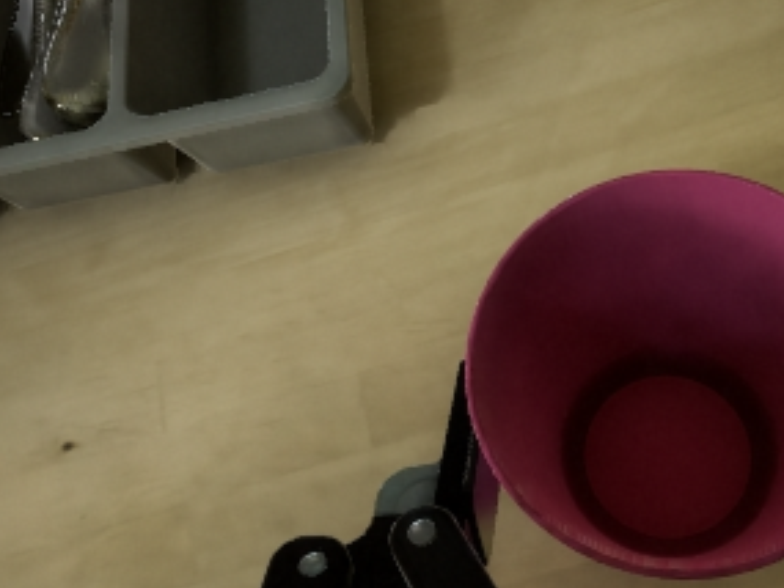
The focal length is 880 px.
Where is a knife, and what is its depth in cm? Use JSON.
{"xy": [23, 28], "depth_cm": 29.5}
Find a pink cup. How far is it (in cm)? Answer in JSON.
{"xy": [667, 446], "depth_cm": 23.4}
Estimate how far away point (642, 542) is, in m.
0.225
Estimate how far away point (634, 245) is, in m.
0.191
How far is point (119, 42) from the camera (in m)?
0.256
